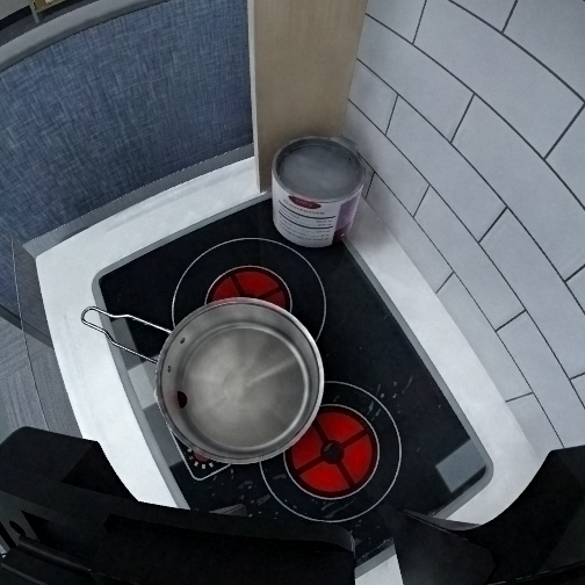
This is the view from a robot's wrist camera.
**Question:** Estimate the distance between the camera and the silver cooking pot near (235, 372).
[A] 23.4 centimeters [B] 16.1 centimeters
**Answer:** A

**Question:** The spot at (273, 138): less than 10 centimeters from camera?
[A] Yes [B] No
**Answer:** B

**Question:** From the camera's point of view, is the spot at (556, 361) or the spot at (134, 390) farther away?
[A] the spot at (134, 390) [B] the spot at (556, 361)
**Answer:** A

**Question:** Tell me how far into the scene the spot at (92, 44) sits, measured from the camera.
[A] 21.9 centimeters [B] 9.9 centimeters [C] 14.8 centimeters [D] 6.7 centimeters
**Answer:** A

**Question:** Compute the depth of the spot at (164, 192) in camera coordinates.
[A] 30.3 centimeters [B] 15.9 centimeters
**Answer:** A

